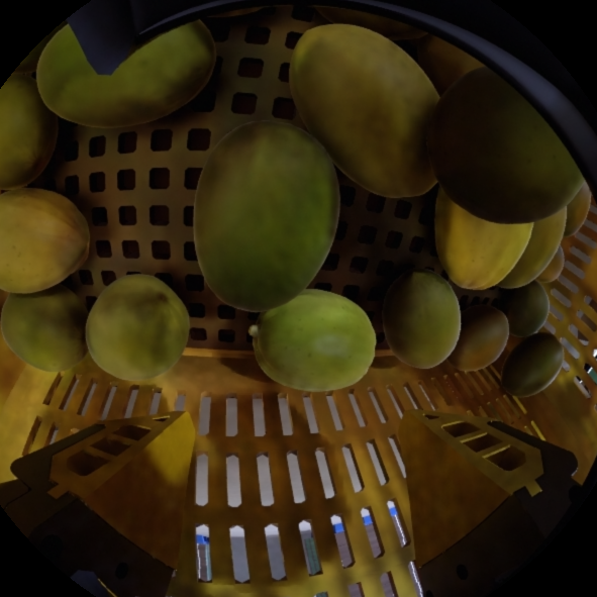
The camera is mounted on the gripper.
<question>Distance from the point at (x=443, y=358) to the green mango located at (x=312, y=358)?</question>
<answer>about 97 mm</answer>
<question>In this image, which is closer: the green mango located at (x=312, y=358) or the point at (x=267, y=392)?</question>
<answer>the green mango located at (x=312, y=358)</answer>
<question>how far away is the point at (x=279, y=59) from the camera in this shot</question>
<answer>about 74 mm</answer>
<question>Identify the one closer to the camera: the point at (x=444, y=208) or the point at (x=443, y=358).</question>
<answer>the point at (x=444, y=208)</answer>
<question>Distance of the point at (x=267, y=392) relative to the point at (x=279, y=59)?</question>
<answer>about 181 mm</answer>
